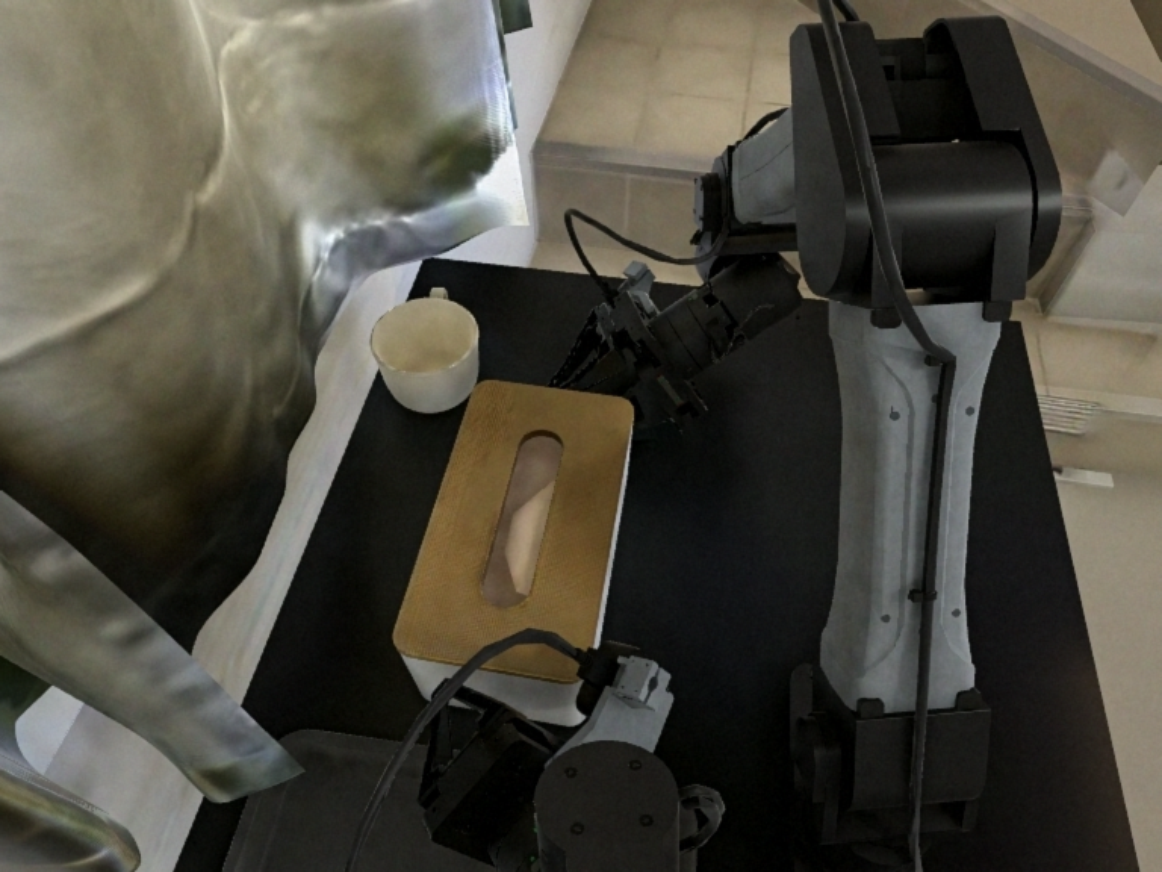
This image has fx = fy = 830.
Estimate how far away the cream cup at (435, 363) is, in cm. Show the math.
Actual size: about 10.1 cm
Edges: (406, 301), (456, 405)
Size in the image = sqrt((456 - 406)^2 + (405 - 301)^2) = 115 px
Distance = focal length * actual size / size in the image = 830 * 10.1 / 115 = 72.9 cm
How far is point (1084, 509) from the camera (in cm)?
151.2
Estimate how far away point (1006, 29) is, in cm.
36.8
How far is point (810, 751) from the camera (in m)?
0.42
